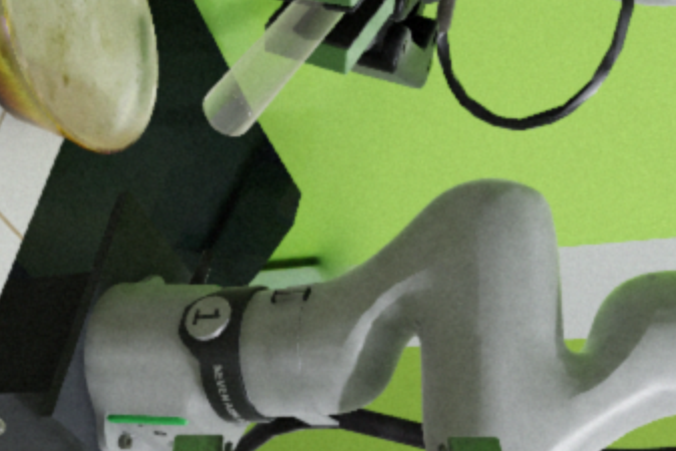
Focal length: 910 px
Question: width of the clear tube @ (283, 45) in centimeters? Reply in plain English.
Answer: In reality, the clear tube @ (283, 45) is 1.1 cm wide.

Question: Report the depth value at the cream round container @ (49, 41). Answer in centimeters. Reply in plain English.
Answer: Judging by eye, the cream round container @ (49, 41) is 69.1 cm from the camera.

